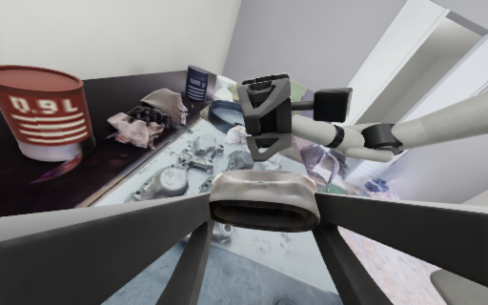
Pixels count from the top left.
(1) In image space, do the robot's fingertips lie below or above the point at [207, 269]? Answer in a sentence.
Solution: The robot's fingertips appear above the point at [207, 269] in the image.
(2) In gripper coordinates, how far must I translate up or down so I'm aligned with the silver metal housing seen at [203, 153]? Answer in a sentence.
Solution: It's 22 mm down.
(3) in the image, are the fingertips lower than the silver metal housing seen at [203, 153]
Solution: Yes.
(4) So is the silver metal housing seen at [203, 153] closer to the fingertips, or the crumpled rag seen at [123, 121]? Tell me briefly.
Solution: Nearer: the silver metal housing
